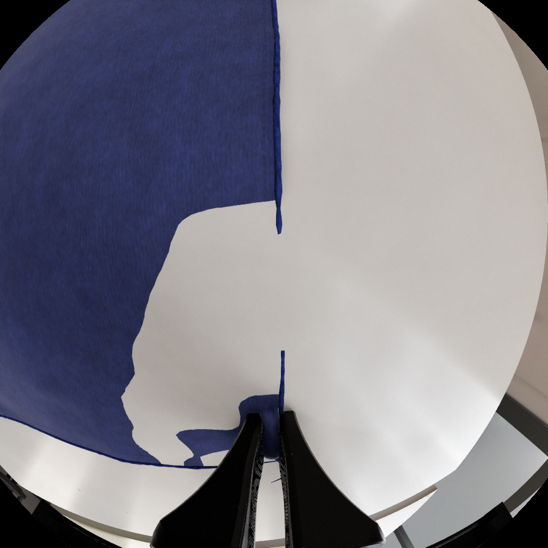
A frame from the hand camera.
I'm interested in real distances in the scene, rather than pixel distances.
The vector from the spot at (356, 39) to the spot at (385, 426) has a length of 21 centimetres.
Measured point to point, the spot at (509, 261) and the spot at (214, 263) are 18 centimetres apart.
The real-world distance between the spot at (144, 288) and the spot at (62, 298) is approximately 4 centimetres.
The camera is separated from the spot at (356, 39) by 6 centimetres.
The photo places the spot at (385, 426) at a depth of 11 centimetres.
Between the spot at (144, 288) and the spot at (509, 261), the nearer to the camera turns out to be the spot at (144, 288).
